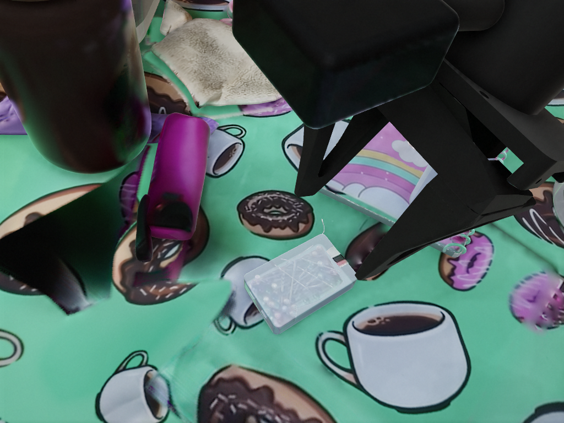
lens-to-pixel 117,28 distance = 24 cm
lens-to-pixel 67,138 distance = 27 cm
lens-to-pixel 1,3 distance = 21 cm
lens-to-pixel 76,89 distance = 25 cm
lens-to-pixel 168,131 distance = 32 cm
lens-to-pixel 100,125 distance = 27 cm
